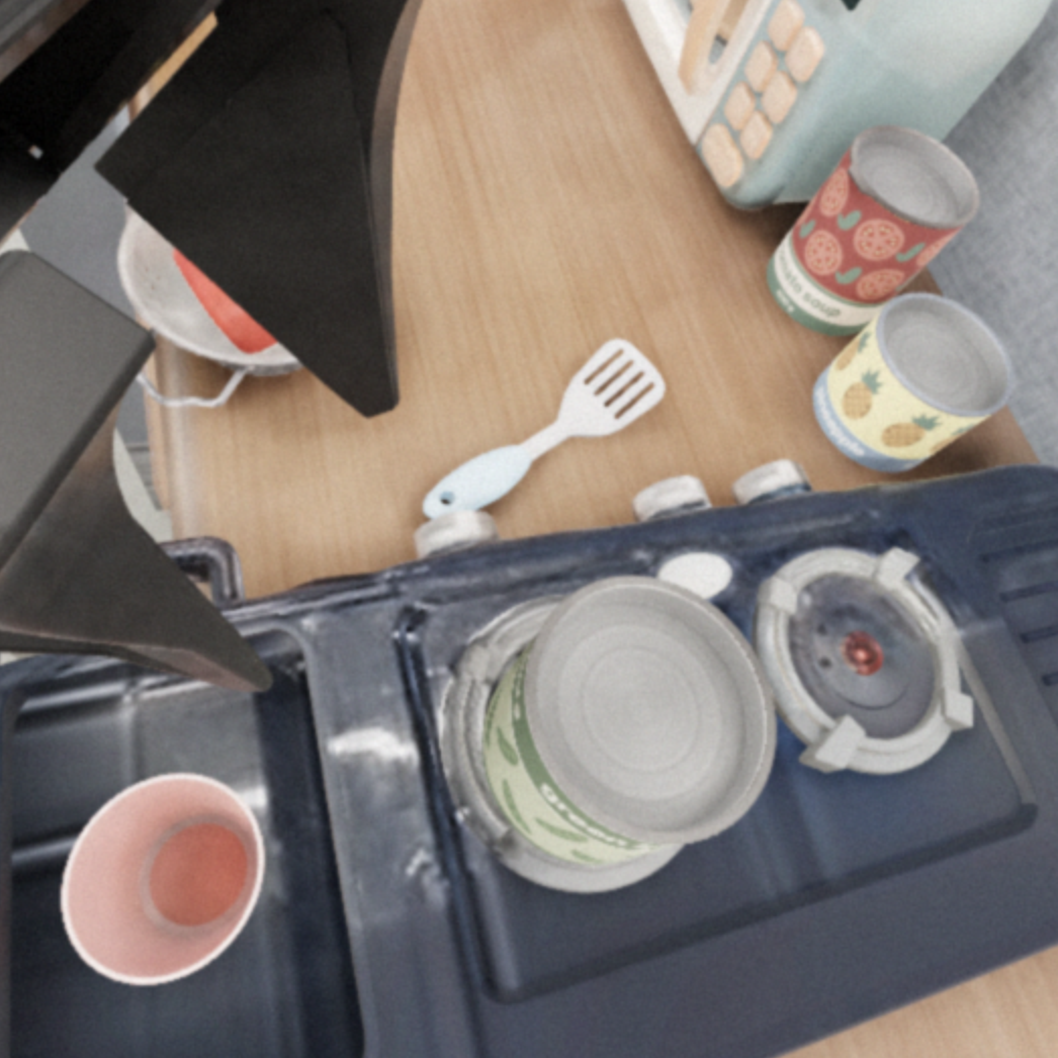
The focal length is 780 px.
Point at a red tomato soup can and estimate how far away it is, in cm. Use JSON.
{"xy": [828, 263], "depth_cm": 36.6}
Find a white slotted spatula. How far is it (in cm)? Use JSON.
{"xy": [581, 409], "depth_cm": 34.3}
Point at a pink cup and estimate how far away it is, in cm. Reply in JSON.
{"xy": [166, 864], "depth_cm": 22.4}
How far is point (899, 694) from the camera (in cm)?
26.3
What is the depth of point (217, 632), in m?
0.12
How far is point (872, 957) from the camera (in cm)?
22.6
